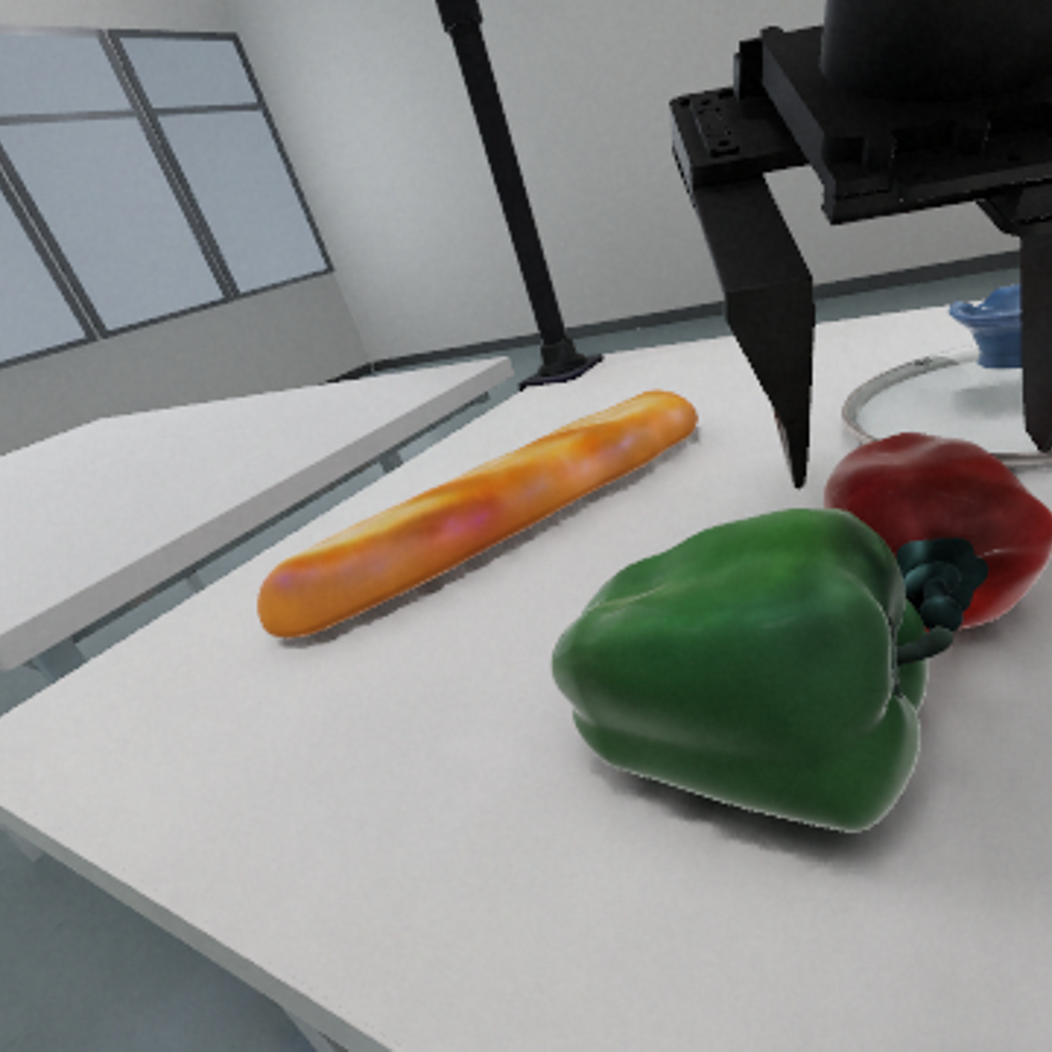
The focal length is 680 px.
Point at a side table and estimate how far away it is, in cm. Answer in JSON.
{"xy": [74, 553], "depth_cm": 57.8}
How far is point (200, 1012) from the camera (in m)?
1.004
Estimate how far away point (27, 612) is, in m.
0.475
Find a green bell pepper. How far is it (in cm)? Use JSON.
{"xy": [696, 664], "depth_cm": 14.5}
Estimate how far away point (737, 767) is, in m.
0.155
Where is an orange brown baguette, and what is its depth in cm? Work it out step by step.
Pixel: (460, 512)
Edges: (260, 617), (689, 403)
Apparent size = √((689 - 260)² + (617 - 403)²) = 479 px
Actual size ≈ 26.6 cm
Distance = focal length · actual size / apparent size = 680 · 26.6 / 479 = 37.8 cm
